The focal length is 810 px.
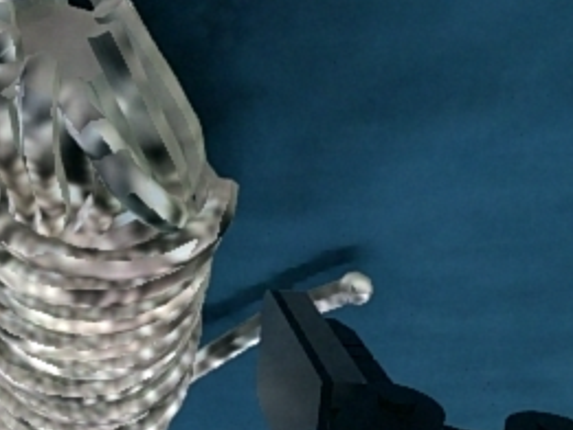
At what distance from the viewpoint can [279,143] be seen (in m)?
0.160

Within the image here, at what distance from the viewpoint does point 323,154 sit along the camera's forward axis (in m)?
0.164

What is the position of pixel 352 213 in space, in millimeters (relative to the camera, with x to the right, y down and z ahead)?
(13, -1, 179)

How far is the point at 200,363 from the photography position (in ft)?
0.639

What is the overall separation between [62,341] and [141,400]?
0.023 m

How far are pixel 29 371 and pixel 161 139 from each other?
5.3cm

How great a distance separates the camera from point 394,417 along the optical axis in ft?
0.361

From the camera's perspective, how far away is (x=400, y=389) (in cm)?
11.4

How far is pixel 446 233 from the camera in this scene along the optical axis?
189mm

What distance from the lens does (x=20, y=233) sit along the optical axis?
12.3cm

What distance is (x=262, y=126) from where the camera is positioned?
0.156 metres

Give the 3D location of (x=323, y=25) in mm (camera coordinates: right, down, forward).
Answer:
(6, -33, 140)

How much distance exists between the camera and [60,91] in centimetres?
10.5

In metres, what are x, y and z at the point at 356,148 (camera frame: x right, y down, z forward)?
(0.013, -0.014, 0.164)
